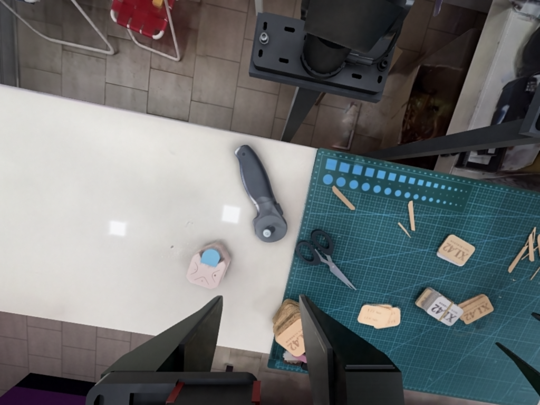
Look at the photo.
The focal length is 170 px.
The camera is separated from the point at <267, 212> by 289 millimetres.
The distance of the red folding chair located at <153, 16> from the point at <160, 401> is about 1577 millimetres.
In the comparison between the point at <416, 203> and the red folding chair located at <153, 16>, the closer to the camera is the point at <416, 203>.
